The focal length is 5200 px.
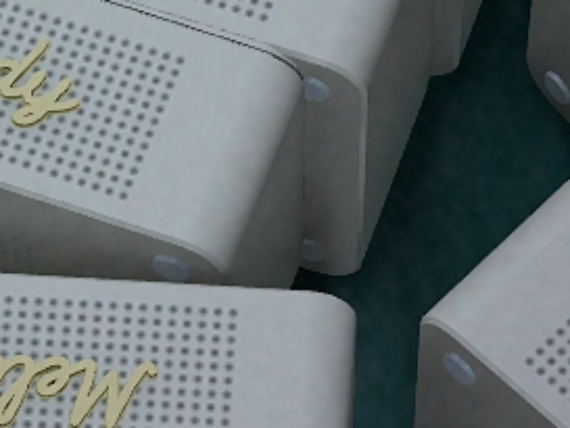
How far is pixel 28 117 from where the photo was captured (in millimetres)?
1067

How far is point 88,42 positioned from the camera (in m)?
1.077

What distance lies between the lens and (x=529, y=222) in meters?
1.063

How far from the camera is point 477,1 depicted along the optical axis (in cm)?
117.5

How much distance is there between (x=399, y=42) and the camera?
3.630 feet

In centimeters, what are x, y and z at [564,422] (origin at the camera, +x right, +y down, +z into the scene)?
(5.6, 4.2, 103.8)

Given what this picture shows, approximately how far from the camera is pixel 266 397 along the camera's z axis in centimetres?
104.1

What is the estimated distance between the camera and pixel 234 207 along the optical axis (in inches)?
41.85

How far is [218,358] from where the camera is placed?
104.4cm

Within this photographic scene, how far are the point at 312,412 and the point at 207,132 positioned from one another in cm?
6.6

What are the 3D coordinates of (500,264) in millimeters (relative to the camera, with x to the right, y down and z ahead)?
(44, 10, 1055)

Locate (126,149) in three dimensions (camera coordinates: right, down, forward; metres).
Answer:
(-0.033, -0.013, 1.066)

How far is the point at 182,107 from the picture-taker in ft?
3.510
